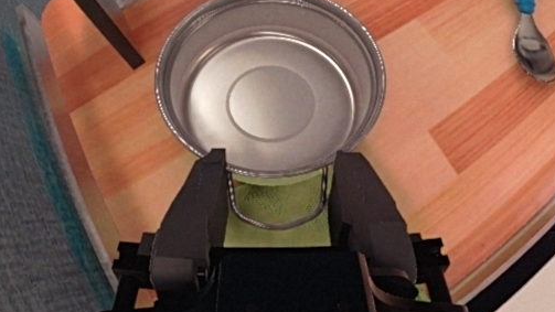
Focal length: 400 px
[request] How close are the fingertips to the spoon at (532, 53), distance-wise? I need it in inches.
[reply] 7.4 inches
